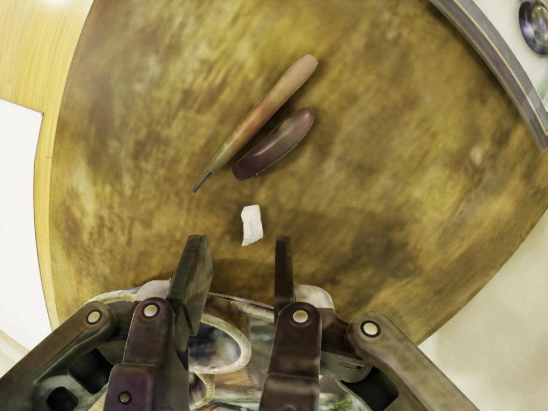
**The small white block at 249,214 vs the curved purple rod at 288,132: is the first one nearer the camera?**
no

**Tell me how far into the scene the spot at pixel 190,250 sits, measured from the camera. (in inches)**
approximately 4 inches

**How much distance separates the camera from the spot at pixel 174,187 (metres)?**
approximately 0.14 metres

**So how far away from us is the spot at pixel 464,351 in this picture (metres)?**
approximately 0.17 metres

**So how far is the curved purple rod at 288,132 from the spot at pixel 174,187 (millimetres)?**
approximately 73 millimetres

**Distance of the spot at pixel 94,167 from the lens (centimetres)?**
approximately 14 centimetres

